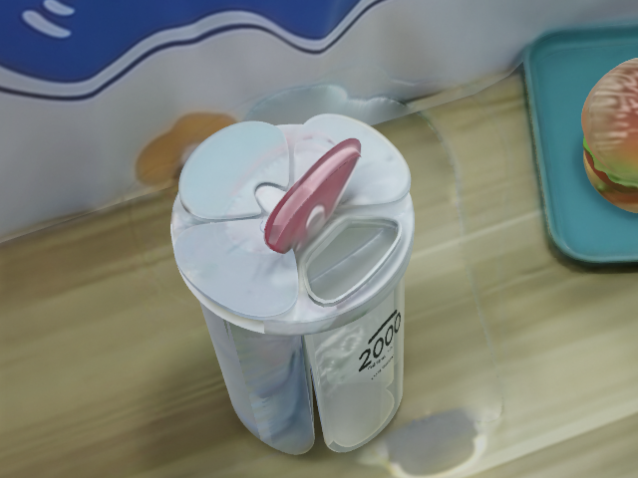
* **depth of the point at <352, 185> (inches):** 31.4
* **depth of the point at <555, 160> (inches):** 41.0
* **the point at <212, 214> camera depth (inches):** 31.0
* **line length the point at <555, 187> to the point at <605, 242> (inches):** 2.2
